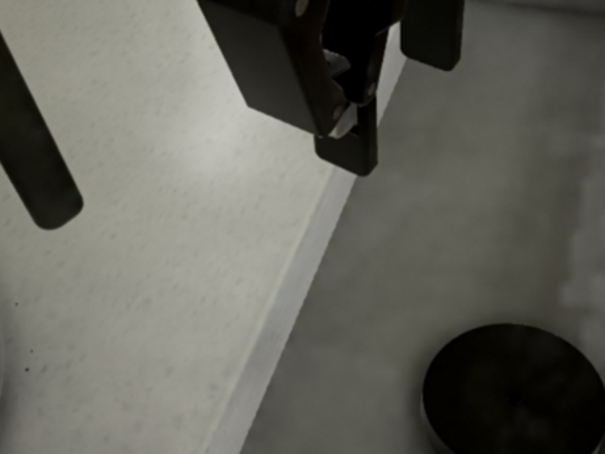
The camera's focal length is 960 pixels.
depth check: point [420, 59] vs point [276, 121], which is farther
point [276, 121]
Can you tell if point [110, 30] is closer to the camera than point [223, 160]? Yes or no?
no
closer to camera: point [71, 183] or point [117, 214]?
point [71, 183]
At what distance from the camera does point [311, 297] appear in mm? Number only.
561
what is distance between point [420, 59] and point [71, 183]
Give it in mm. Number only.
133
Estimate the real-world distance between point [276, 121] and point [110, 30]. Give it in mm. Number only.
113
